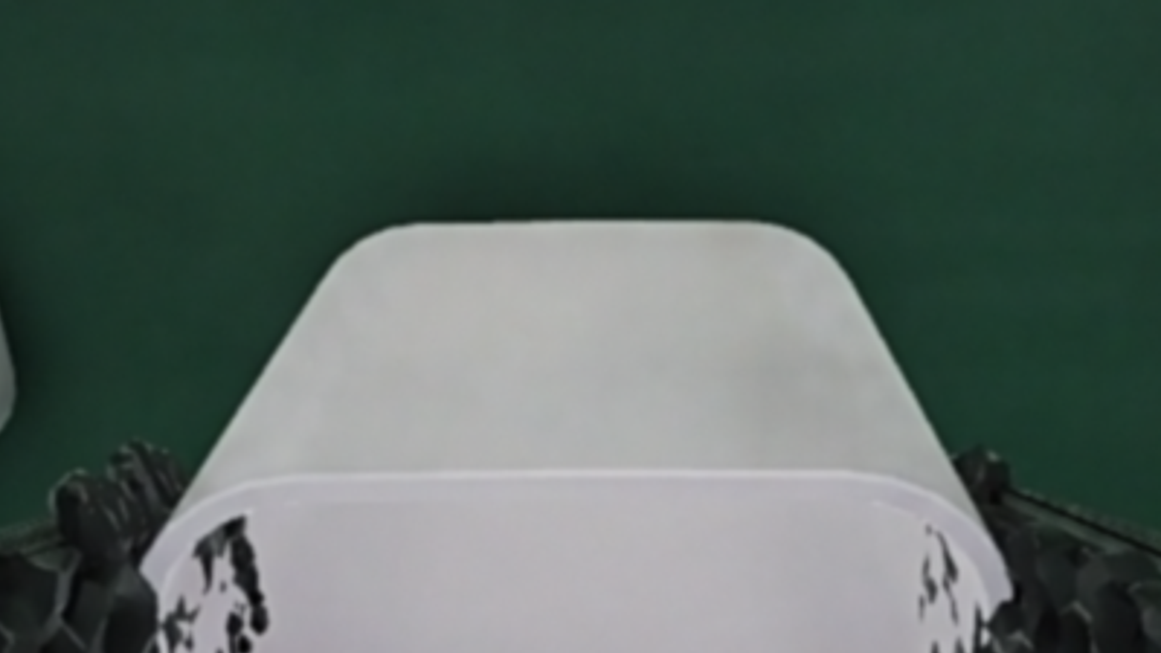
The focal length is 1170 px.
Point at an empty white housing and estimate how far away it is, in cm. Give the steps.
Location: (474, 425)
Endpoints: (148, 549), (998, 549)
Size in the image = 998 - 148 = 850 px
Physical size: about 4.4 cm
Distance from the camera = focal length * physical size / size in the image = 1170 * 4.4 / 850 = 6.1 cm
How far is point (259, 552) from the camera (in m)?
0.080
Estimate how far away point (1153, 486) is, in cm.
13.4
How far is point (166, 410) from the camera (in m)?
0.132
